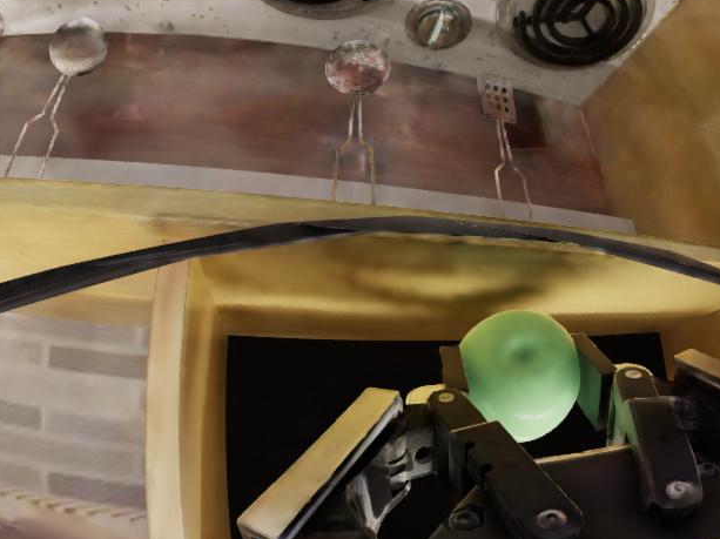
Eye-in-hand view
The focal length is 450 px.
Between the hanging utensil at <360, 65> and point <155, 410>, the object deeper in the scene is the hanging utensil at <360, 65>.
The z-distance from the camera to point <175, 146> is 0.29 m.
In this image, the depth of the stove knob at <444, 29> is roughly 0.30 m.
